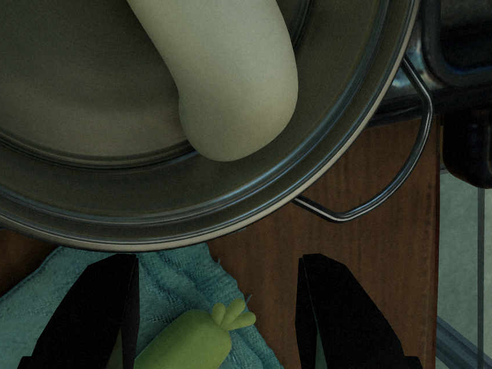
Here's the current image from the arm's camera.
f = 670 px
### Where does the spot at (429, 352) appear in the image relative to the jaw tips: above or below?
Below.

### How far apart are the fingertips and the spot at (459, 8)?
4.6 inches.

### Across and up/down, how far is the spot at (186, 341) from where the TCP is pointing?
0.4 inches to the left; 1.2 inches down.

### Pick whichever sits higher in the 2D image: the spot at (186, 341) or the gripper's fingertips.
The gripper's fingertips.

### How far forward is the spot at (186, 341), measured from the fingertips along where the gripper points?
0.8 inches.

